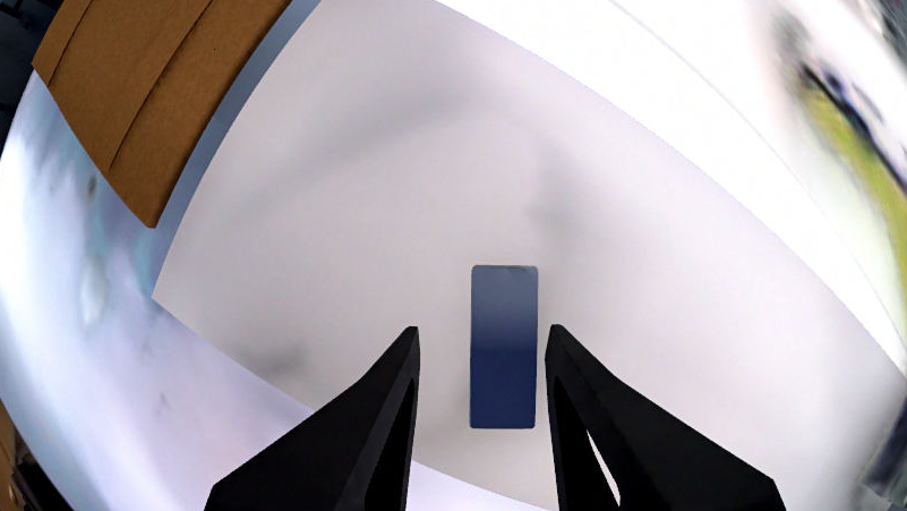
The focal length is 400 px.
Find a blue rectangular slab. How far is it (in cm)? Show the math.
Location: (502, 357)
Endpoints: (470, 348), (537, 348)
Span in the image = 537 − 470 = 67 px
Actual span ≈ 2.3 cm
Distance from the camera = focal length × actual span ÷ span in the image = 400 × 2.3 ÷ 67 = 13.7 cm
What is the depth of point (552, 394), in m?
0.10
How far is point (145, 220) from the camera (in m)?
0.14
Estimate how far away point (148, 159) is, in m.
0.14
